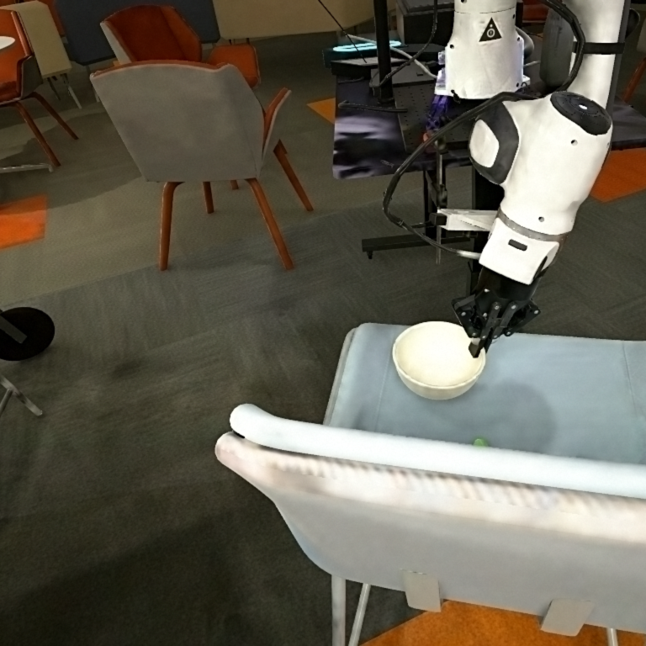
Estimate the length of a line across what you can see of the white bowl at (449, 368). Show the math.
True size ≈ 13.0 cm
Opposite edges: (405, 329), (469, 388)
Size in pixels = √((469 - 405)² + (388 - 329)²) = 87 px
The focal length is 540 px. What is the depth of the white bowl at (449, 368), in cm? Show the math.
Distance = focal length × true size / size in pixels = 540 × 13.0 / 87 = 80.7 cm
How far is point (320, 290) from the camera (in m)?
2.14
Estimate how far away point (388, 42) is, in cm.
117.3
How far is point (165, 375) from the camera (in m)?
1.82
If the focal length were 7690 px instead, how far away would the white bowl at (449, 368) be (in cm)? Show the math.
Distance = focal length × true size / size in pixels = 7690 × 13.0 / 87 = 1149.1 cm
